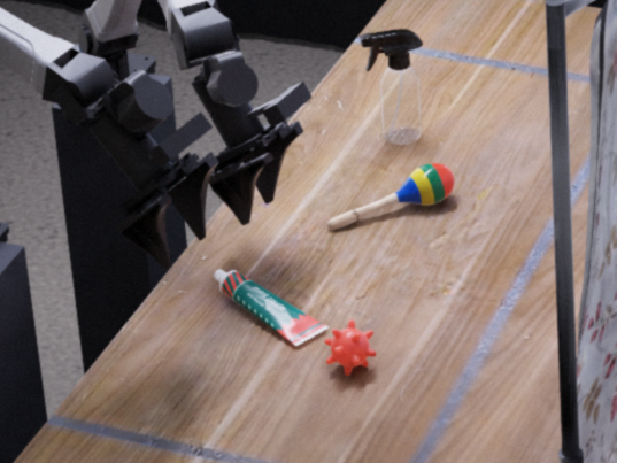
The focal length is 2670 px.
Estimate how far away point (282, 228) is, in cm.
379.4
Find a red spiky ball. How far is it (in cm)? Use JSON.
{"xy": [344, 346], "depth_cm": 346.5}
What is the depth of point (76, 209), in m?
4.217
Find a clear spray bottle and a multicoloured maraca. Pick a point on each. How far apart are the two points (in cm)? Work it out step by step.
Clear spray bottle: pixel (398, 126), depth ≈ 393.7 cm
Multicoloured maraca: pixel (433, 186), depth ≈ 378.4 cm
Difference in the image plane ≈ 9.9 cm
Depth difference = 393.7 − 378.4 = 15.3 cm
Distance = √(difference in the image plane² + depth difference²) = √(9.9² + 15.3²) = 18.2 cm
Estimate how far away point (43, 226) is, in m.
5.442
